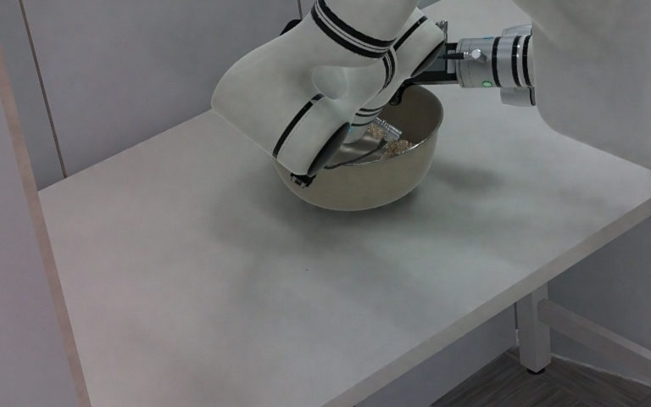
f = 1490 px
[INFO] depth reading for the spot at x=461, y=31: 2.1 m
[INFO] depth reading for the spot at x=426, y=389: 2.6 m
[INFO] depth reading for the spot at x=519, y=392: 2.6 m
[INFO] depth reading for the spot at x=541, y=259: 1.6 m
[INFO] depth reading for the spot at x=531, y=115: 1.9 m
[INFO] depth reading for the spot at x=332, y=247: 1.7 m
